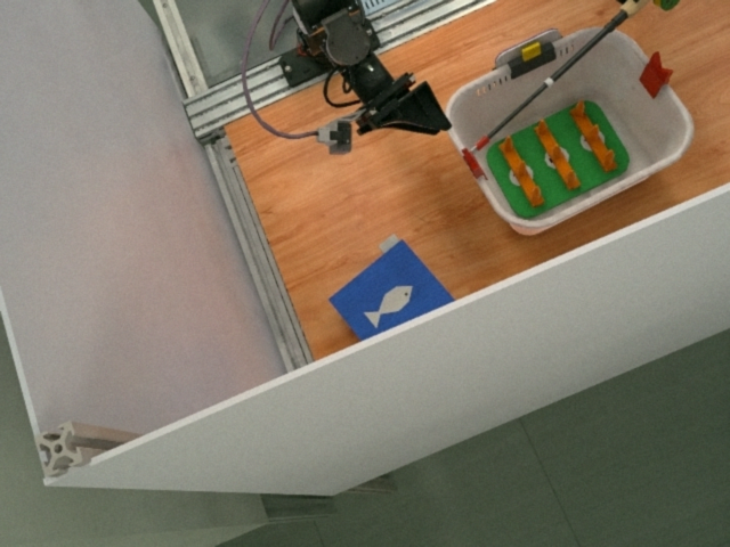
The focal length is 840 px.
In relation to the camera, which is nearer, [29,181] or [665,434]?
[29,181]

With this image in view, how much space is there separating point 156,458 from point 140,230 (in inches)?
18.24

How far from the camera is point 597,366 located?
123.7 centimetres

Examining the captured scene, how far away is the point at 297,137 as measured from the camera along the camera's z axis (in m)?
1.170

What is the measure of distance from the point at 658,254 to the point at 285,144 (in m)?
1.088

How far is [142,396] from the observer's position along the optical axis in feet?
2.681

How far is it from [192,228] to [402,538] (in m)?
1.177

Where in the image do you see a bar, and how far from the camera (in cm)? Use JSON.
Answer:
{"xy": [585, 124], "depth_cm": 153.1}

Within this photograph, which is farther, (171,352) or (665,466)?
(665,466)

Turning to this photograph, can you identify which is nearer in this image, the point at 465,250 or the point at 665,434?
the point at 465,250

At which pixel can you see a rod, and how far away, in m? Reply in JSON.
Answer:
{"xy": [625, 14], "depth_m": 1.256}

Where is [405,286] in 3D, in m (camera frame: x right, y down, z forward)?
(0.070, 0.023, 1.447)

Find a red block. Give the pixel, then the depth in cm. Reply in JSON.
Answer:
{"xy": [655, 82], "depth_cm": 137.7}

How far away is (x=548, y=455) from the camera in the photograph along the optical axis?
7.041 feet

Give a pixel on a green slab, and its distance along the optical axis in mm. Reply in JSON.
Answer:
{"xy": [578, 157], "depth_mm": 1528}

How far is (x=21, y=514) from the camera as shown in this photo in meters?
0.781

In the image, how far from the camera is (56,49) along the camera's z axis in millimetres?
1031

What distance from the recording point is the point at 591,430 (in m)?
2.144

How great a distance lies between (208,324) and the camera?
46.14 inches

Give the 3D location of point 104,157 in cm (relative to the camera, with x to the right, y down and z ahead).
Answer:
(-32.1, -14.2, 103.2)

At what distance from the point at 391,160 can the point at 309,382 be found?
41.17 inches
